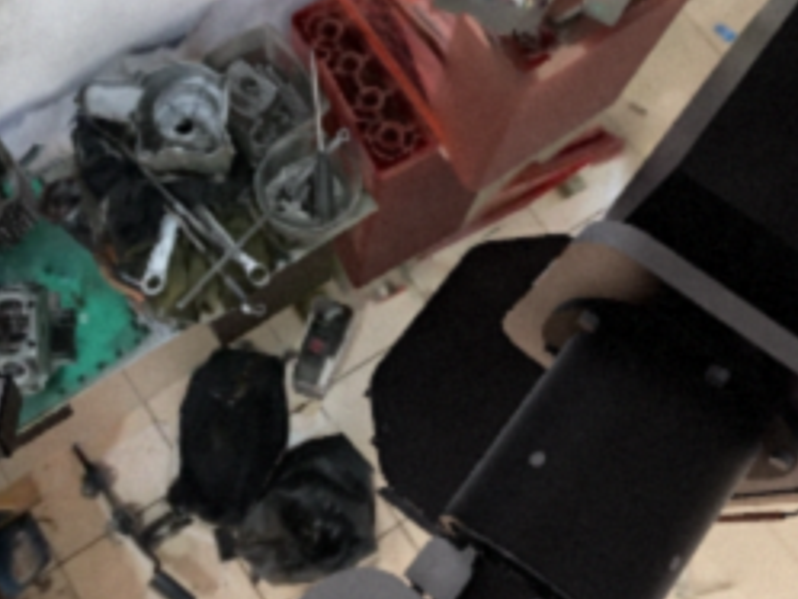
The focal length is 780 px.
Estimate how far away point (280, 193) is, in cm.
107.1
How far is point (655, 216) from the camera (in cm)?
40.8
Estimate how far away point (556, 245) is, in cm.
130.1
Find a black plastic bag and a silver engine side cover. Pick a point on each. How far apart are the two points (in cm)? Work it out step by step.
Black plastic bag: at (296, 520), depth ≈ 140.4 cm
Silver engine side cover: at (149, 113), depth ≈ 101.0 cm
Offset in the image plane ≈ 63.8 cm
Depth offset = 140.4 − 101.0 = 39.4 cm
Straight-line distance = √(offset in the image plane² + depth offset²) = √(63.8² + 39.4²) = 75.0 cm
